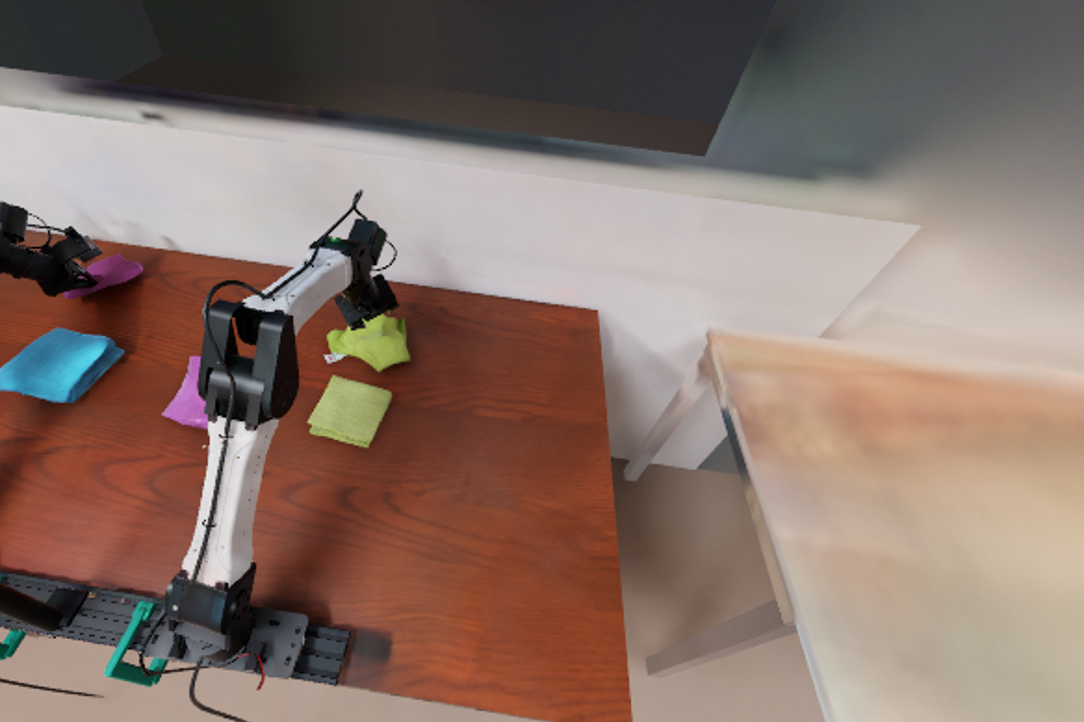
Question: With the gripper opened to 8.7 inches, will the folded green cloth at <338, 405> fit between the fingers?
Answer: Yes.

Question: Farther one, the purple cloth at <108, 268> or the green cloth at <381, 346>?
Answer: The purple cloth.

